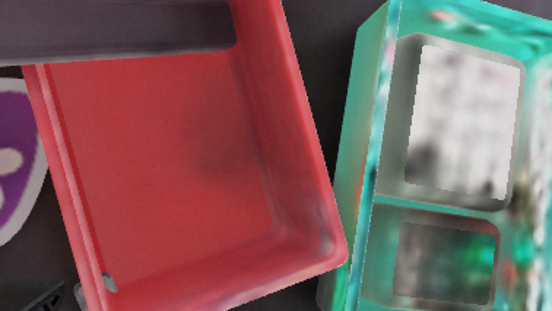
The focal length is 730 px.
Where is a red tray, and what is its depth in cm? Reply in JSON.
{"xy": [224, 222], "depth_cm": 31.0}
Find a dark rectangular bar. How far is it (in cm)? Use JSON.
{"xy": [13, 32], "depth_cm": 21.4}
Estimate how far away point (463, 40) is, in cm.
34.4
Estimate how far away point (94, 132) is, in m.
0.293
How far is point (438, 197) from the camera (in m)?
0.305
